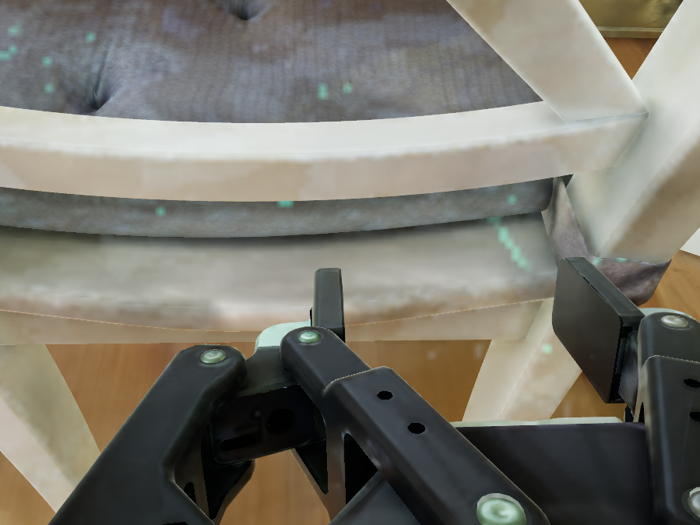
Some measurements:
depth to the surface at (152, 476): 8.5 cm
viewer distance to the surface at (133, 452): 9.0 cm
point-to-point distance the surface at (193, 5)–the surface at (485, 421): 33.6 cm
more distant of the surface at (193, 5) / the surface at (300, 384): the surface at (193, 5)
